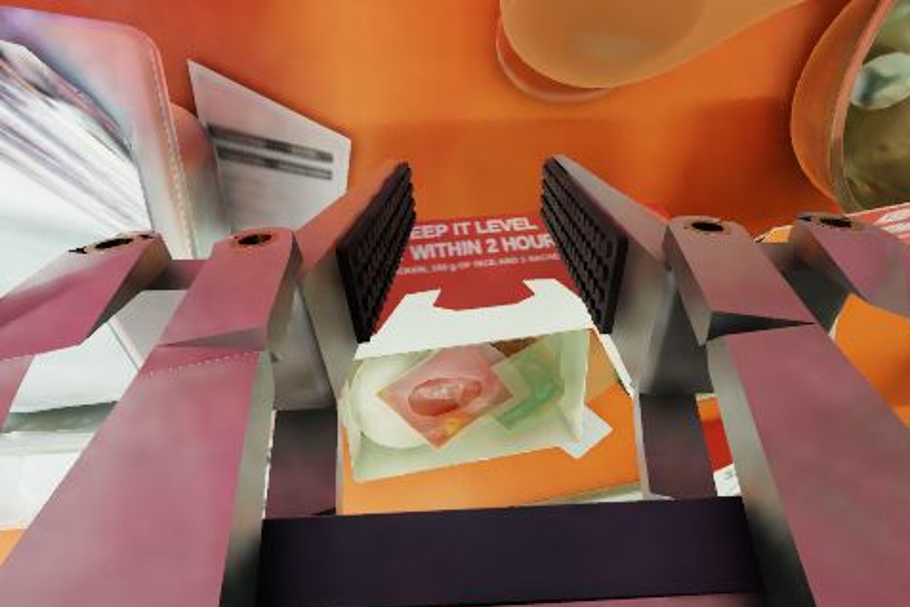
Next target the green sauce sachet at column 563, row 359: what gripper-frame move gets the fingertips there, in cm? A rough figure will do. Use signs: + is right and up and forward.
[6, -14, 7]
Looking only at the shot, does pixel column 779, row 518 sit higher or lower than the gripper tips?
lower
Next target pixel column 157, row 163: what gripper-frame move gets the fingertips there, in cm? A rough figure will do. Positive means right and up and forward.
[-11, 1, 1]
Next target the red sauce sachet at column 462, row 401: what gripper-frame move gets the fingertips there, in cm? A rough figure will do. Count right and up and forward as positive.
[-1, -16, 6]
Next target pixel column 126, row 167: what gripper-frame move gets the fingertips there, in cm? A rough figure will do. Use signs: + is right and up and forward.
[-13, 0, 2]
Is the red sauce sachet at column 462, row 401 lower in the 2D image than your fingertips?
yes
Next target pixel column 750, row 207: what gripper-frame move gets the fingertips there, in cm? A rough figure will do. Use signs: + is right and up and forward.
[22, -6, 16]
